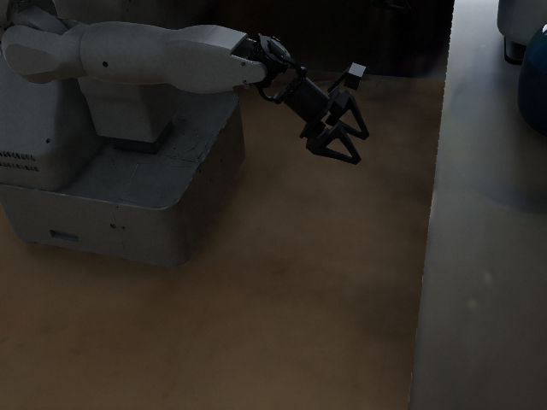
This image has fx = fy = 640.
**Depth reading at the spot at pixel (485,219) (metres)? A rough figure will do. Digits only.**
0.6

**depth check: the spot at pixel (138,302) vs the spot at pixel (438,63), which is farther**
spot at pixel (438,63)

**So how far away from us is the spot at pixel (281,199) in this picture (metres)? A rough figure will do. Digits only.**
1.8

**Is the spot at pixel (387,154) located more distant from the camera compared to the spot at pixel (186,234)?**
yes

**Give me the range from the camera to the spot at pixel (368,227). Answer in metres. A rough figure will do. Digits only.**
1.7

